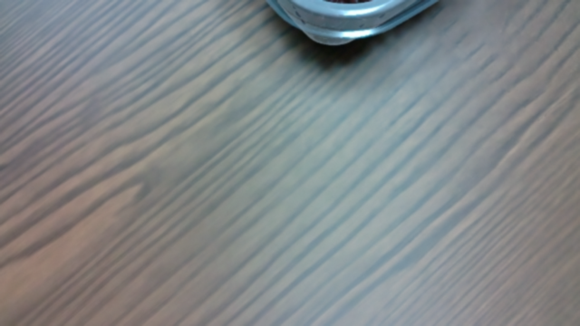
Along the viewing direction, how far away is point 376,90? A rough figure will do. Don't use digits.
=> Twenty-eight centimetres.
I want to know how far point 376,90 is from point 153,116. A rough figure will do. Don't use digits.
=> Twelve centimetres.
Is point 372,203 less than 20 centimetres from the camera?
=> No.
I want to know how far point 132,205 is from the camera. A rough figure will do. Don't use digits.
=> Twenty-seven centimetres.
Estimate, in the real 3D scene, the distance from point 372,203 to point 545,58. A rough figure will do. Don't use digits.
=> Thirteen centimetres.
